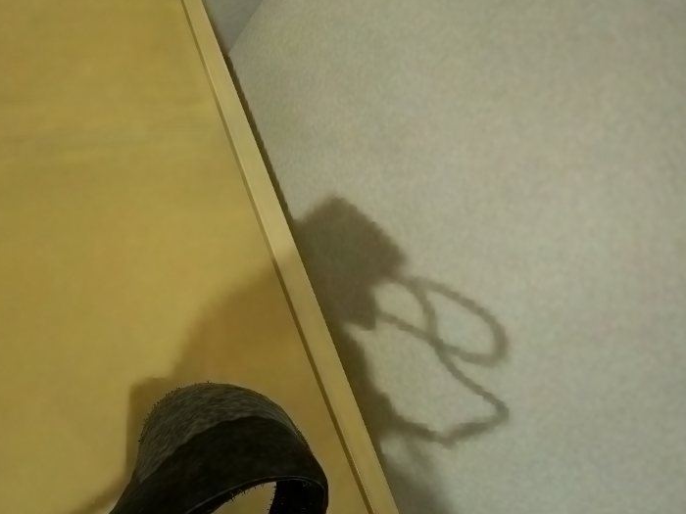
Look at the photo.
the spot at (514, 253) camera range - 0.251 m
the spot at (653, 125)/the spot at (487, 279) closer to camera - the spot at (653, 125)
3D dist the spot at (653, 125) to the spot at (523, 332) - 0.147 m
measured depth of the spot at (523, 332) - 0.250 m
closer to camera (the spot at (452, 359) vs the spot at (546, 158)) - the spot at (546, 158)
